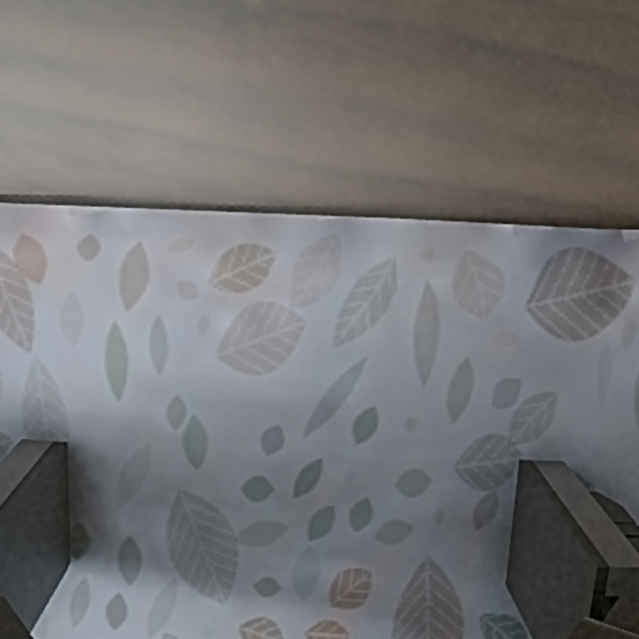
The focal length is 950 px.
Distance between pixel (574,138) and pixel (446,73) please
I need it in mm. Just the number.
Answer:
22
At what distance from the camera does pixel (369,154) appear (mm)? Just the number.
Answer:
148
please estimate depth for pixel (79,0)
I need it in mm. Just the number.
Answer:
141
